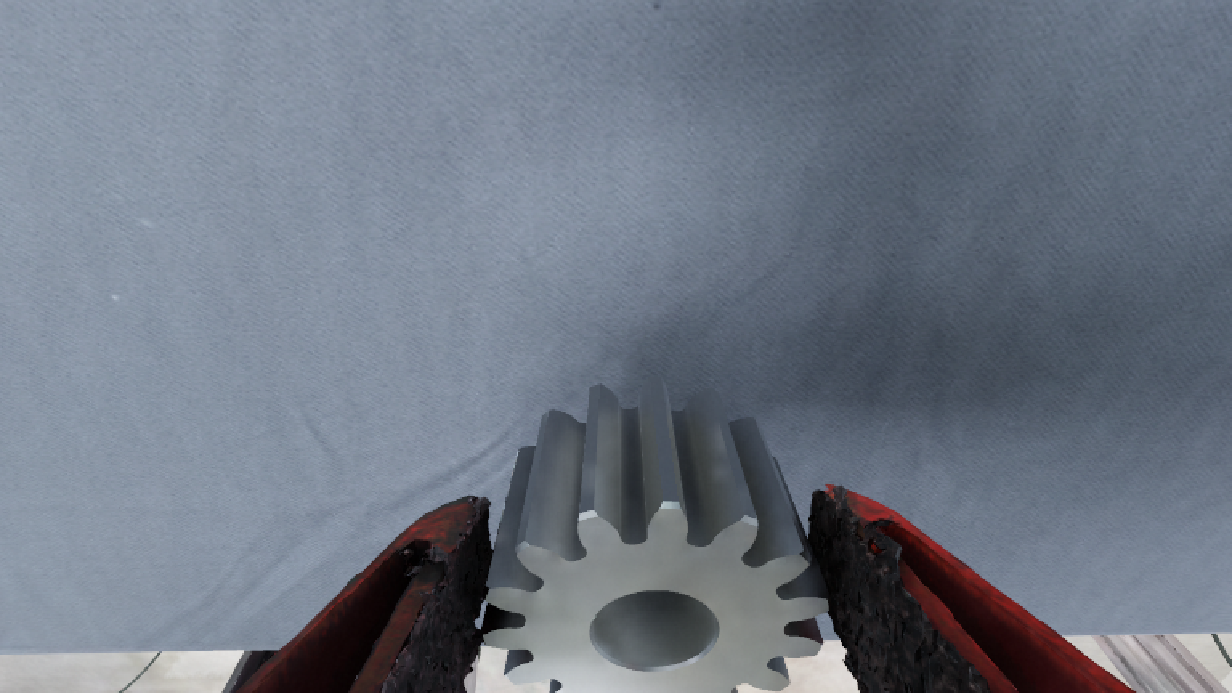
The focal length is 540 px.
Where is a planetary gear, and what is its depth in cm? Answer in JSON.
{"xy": [698, 498], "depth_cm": 6.5}
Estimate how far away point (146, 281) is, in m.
0.123
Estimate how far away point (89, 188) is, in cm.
11.3
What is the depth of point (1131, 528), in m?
0.164
